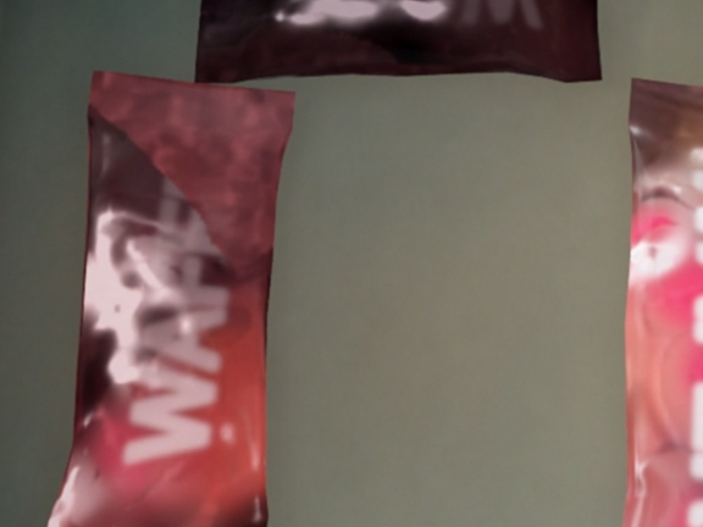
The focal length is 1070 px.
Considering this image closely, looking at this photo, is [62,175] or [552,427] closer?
[552,427]

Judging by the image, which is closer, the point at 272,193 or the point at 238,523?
the point at 238,523

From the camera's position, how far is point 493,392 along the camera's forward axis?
18.9 cm

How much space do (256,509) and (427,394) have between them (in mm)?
37

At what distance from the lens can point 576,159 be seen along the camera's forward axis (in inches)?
8.05

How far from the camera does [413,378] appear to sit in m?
0.191

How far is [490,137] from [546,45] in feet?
0.065

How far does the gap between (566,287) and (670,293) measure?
0.070 feet

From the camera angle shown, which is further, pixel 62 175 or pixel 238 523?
pixel 62 175

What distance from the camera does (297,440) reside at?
0.188 meters

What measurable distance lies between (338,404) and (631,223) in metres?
0.064

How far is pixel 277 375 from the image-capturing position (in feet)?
0.631

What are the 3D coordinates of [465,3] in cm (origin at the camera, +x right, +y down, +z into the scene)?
(2.1, -4.9, 20.2)

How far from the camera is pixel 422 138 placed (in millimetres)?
208

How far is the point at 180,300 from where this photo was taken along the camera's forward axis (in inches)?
7.43

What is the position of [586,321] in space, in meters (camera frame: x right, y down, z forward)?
(0.043, 0.011, 0.192)

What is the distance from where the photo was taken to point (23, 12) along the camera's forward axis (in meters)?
0.221
